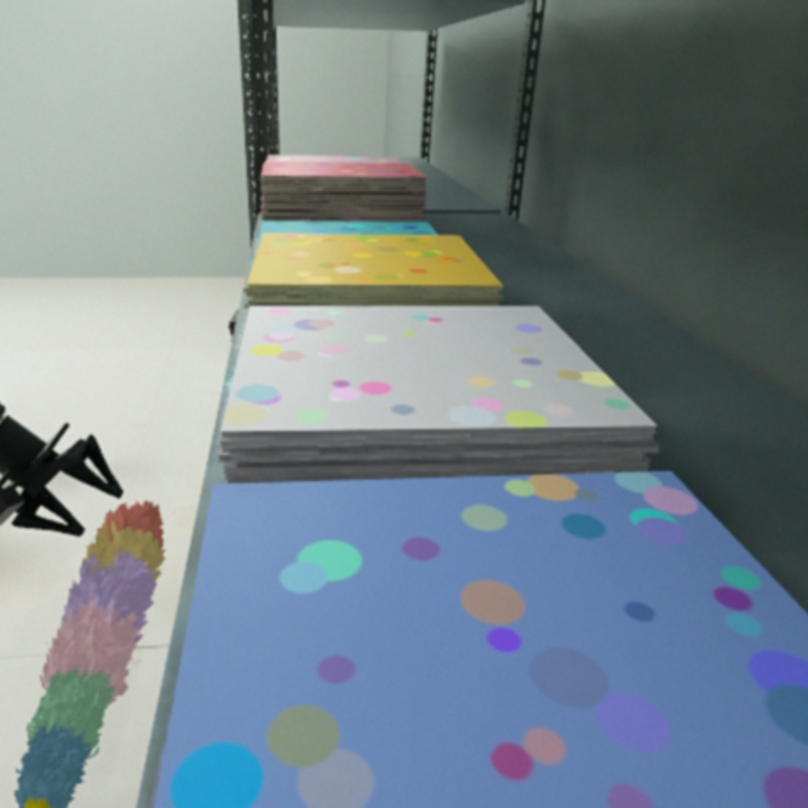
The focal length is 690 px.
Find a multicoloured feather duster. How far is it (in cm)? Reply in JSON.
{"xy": [59, 737], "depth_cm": 62.3}
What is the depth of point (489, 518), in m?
0.390
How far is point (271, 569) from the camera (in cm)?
34.6
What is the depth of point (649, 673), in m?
0.291
